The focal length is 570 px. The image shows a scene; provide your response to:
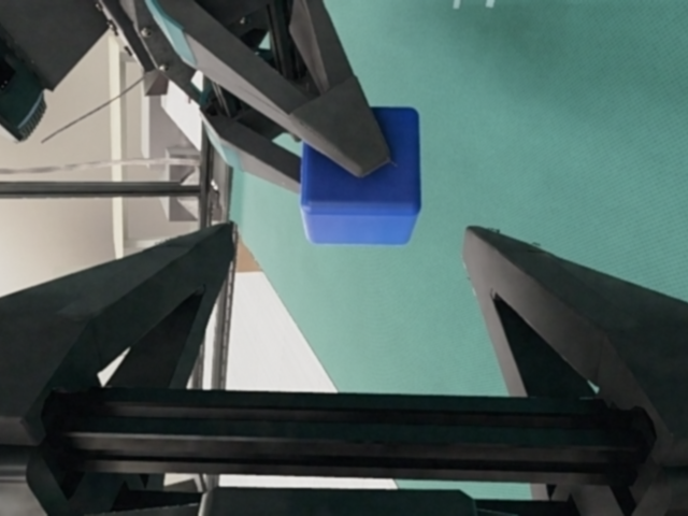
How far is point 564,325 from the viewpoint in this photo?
105 mm

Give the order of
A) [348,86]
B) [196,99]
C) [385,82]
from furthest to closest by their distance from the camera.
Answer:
[385,82] → [196,99] → [348,86]

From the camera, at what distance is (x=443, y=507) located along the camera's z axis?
5.6 centimetres

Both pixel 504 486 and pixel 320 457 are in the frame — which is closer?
pixel 320 457

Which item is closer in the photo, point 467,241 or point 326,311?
point 467,241

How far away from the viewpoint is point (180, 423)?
89 mm

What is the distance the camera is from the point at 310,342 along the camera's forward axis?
507 mm

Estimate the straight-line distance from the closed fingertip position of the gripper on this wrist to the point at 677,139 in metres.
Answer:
0.113

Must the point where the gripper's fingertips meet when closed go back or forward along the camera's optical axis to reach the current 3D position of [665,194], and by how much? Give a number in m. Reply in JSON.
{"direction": "forward", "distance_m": 0.022}

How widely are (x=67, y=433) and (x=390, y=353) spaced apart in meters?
0.294

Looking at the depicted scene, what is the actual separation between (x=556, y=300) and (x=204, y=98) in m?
0.204

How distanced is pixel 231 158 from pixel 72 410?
17.8 cm

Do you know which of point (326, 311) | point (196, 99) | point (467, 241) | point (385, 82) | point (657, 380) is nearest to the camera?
point (657, 380)

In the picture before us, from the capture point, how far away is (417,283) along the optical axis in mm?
337

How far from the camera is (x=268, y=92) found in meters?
0.180

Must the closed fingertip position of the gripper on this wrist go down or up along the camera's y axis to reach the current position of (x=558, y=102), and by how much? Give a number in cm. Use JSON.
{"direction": "up", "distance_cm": 5.8}

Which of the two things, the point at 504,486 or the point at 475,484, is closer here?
the point at 504,486

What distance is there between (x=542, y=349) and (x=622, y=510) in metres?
0.049

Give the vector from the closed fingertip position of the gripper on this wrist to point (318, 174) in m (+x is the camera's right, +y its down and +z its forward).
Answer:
(-0.010, -0.023, 0.022)

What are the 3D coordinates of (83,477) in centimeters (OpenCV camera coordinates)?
(-4.4, 3.7, 9.5)

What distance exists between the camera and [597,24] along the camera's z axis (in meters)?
0.213

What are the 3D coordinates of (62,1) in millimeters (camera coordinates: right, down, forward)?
(-112, -102, 226)

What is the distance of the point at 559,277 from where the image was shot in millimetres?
117

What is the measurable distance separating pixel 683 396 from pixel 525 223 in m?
0.176

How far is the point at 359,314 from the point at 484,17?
0.215 m

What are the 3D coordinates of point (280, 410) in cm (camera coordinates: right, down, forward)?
(-1.0, 2.5, 9.3)

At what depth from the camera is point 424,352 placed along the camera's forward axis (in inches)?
13.12
